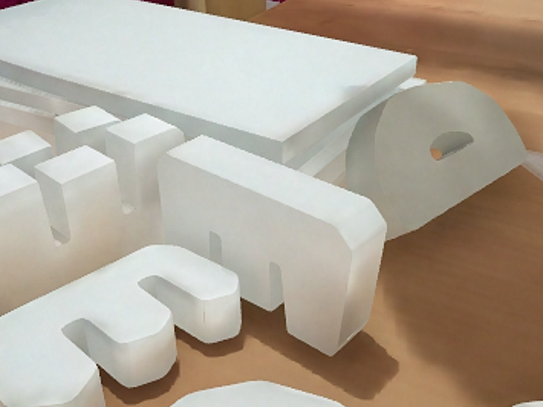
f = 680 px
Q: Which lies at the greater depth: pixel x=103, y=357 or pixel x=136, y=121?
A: Pixel x=136, y=121.
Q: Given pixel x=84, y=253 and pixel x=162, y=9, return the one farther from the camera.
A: Pixel x=162, y=9.
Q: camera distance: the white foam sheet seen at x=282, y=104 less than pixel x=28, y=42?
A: Yes.
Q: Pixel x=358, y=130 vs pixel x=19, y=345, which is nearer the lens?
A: Pixel x=19, y=345.
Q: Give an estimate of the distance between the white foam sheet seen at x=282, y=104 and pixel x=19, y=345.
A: About 4.0 inches.
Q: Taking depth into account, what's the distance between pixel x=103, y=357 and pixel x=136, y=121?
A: About 2.8 inches.
